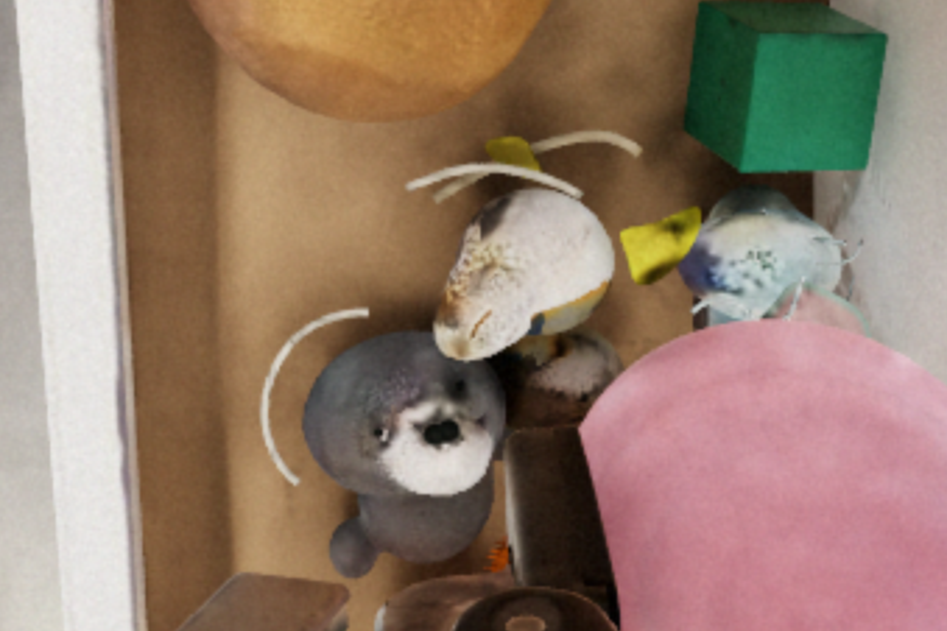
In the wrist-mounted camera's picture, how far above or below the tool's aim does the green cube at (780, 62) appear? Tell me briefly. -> Move 1.5 centimetres up.
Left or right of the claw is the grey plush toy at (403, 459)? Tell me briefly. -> Left, as far as I can tell.
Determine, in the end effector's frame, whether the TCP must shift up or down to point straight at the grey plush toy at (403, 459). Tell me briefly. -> You'd move down.
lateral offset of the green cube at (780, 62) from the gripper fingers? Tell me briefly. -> For the green cube at (780, 62): 3.4 centimetres right.
